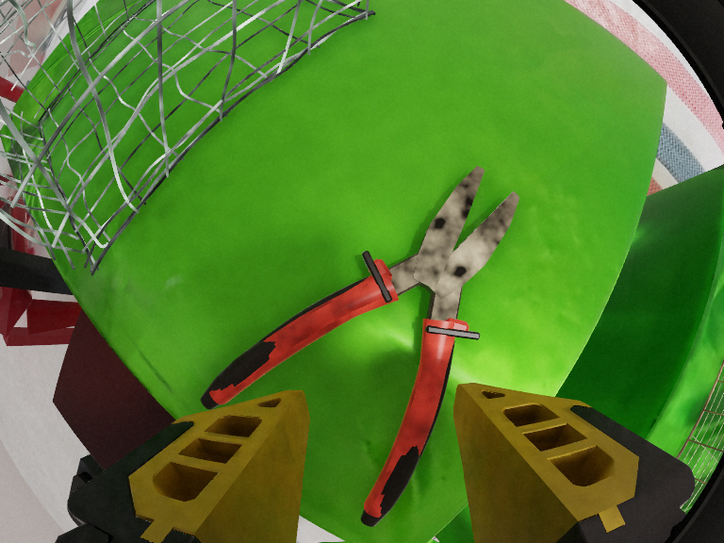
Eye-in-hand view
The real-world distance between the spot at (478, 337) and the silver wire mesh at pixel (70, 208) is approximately 7 inches.
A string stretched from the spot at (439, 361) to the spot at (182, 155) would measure 7 inches.
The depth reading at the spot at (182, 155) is 6 inches.
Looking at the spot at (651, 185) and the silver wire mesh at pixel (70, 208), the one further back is the spot at (651, 185).
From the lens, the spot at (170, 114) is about 6 inches away.
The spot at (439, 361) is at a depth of 5 inches.
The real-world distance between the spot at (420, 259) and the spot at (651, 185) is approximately 21 inches.
